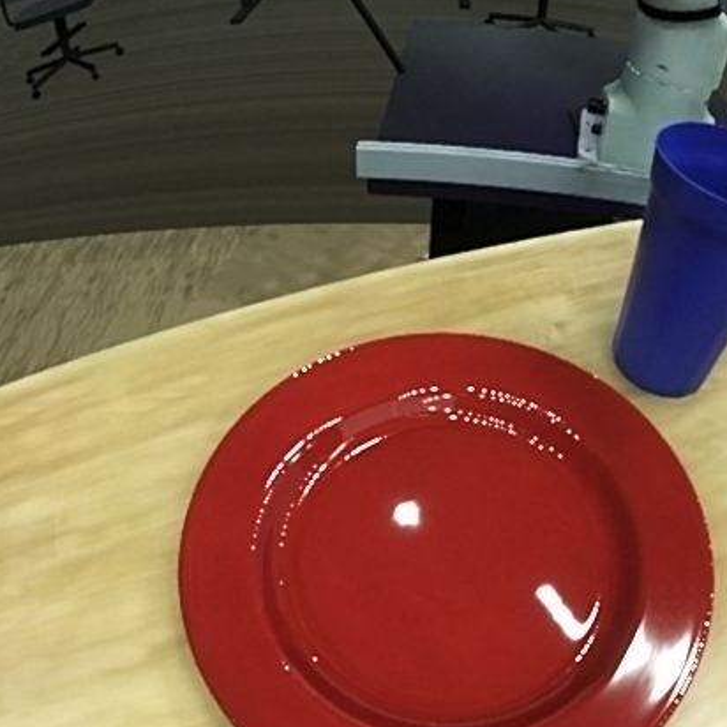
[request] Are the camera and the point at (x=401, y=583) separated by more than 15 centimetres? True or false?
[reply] true
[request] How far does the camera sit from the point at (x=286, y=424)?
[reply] Close to 33.0 centimetres.
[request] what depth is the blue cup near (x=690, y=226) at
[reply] Depth: 25.9 centimetres.
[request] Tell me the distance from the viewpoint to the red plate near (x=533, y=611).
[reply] Somewhere near 26.7 centimetres.
